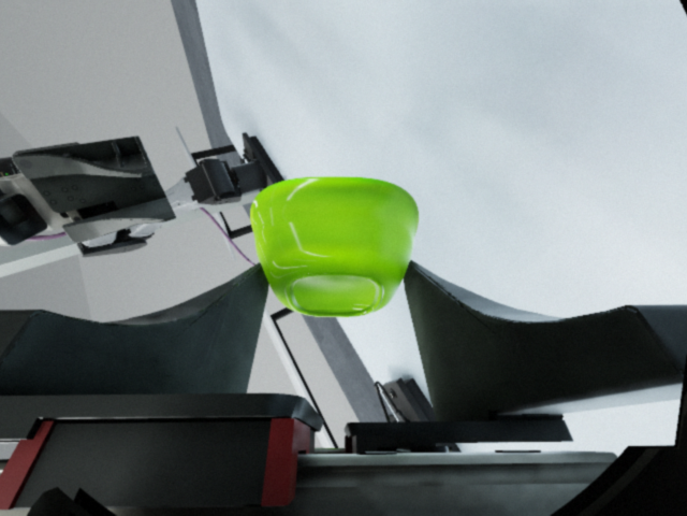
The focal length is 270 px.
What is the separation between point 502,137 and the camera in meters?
0.179

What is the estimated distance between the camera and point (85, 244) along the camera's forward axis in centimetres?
52.1

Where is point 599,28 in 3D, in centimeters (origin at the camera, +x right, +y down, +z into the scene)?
(12.1, -10.8, 12.6)

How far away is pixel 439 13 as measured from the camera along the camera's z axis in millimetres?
183

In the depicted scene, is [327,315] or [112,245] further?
[112,245]

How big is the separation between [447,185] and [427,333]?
15.6cm

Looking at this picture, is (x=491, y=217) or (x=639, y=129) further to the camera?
(x=491, y=217)

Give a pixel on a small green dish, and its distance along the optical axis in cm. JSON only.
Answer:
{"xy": [322, 264], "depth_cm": 11.9}

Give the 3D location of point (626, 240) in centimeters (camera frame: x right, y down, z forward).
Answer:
(15.5, -1.0, 14.6)

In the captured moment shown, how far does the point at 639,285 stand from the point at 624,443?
0.125 meters

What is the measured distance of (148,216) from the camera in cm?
27.3

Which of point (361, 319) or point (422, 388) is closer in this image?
point (422, 388)

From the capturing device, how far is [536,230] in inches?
7.23

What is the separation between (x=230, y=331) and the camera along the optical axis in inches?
4.06

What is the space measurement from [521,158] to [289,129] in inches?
15.38

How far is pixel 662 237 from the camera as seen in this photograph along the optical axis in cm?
13.4

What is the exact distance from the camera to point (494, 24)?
15.9cm

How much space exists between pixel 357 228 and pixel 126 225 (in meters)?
0.288
